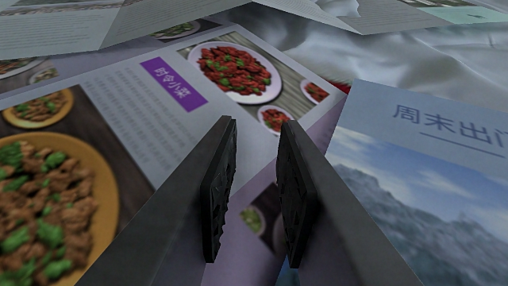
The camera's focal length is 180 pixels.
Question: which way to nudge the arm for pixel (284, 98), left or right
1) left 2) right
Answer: 2)

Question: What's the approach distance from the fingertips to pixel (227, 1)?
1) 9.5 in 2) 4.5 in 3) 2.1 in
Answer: 2)

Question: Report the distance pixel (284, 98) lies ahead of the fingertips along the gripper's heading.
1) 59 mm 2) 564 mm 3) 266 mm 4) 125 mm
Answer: 1)

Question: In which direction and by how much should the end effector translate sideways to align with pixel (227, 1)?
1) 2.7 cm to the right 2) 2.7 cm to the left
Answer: 2)

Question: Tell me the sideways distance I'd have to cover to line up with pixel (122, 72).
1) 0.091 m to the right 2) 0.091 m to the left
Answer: 2)

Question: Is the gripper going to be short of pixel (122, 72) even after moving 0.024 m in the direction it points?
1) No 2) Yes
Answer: 2)

